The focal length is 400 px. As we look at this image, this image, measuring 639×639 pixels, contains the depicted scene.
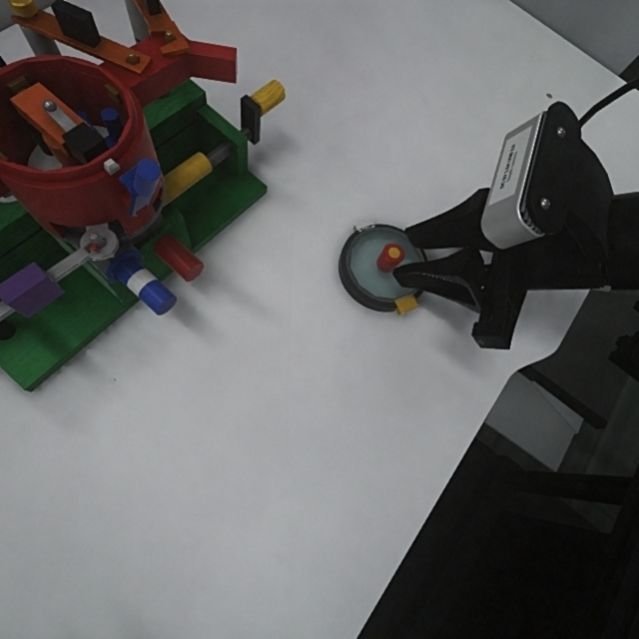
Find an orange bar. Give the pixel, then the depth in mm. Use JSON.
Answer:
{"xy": [79, 21], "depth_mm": 204}

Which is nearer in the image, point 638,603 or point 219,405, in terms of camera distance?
point 219,405

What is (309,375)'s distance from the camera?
330mm

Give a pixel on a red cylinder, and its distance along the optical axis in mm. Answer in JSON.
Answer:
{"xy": [187, 264], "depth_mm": 283}

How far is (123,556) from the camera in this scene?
0.890ft

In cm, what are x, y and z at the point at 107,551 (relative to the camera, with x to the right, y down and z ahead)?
(-14.2, 15.5, 27.1)

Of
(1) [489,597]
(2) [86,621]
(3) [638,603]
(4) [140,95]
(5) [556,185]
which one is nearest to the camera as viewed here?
(5) [556,185]

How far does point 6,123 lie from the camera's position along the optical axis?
213 millimetres

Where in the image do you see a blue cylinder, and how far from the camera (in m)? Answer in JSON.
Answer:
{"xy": [153, 287], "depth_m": 0.247}

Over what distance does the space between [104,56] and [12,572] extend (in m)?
0.316

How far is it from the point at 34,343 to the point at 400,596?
0.806m

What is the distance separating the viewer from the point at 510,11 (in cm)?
52.2

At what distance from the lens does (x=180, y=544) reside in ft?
0.914

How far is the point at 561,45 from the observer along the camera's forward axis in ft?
1.697

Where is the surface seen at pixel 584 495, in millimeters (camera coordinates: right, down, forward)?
(424, 282, 648)

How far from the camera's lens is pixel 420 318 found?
363 millimetres

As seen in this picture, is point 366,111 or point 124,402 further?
point 366,111

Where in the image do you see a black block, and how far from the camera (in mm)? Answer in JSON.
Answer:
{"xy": [87, 144], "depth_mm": 195}

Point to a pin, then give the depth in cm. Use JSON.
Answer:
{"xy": [195, 167], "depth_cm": 27.9}

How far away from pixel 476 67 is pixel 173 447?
52.2cm

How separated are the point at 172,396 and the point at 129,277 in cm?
10.5

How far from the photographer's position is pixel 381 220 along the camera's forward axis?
389mm
